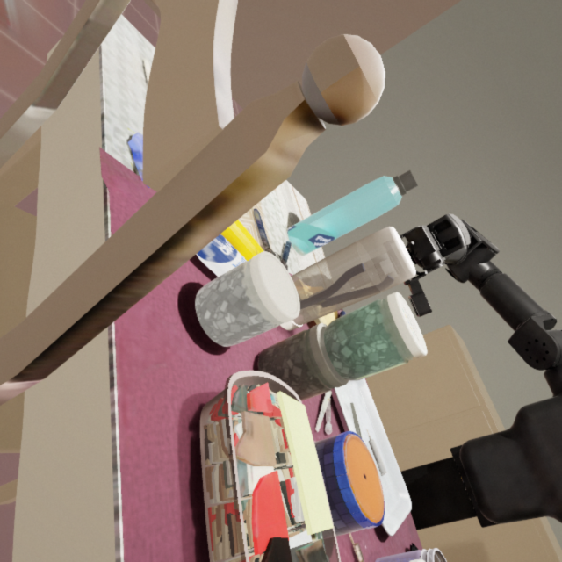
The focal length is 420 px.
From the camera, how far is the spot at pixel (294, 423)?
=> 53.1 centimeters
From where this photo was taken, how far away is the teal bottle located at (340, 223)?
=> 102.5 centimeters
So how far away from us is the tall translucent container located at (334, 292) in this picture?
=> 74.1 centimeters
